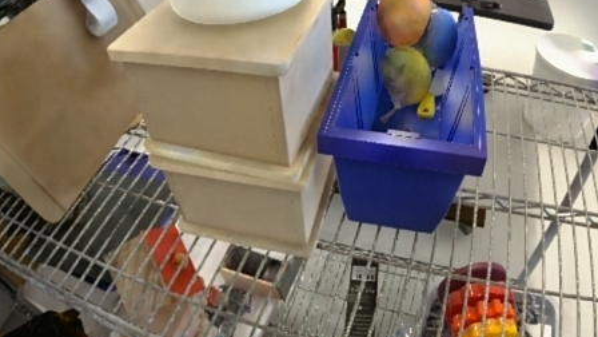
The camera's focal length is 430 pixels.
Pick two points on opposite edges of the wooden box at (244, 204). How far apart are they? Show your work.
Physical span ≈ 15.9 cm
Edges: (179, 209), (329, 198)
Span in the image = √((329 − 179)² + (209 − 198)²) = 150 px
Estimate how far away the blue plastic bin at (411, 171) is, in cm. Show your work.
Physical span ≈ 13.6 cm
Edges: (327, 107), (485, 124)
Span in the image = √((485 − 327)² + (124 − 107)²) = 159 px
Depth = focal length × physical span / span in the image = 430 × 13.6 / 159 = 36.8 cm
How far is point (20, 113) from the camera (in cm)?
44.4
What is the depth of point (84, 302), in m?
0.38
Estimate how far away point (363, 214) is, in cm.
41.9
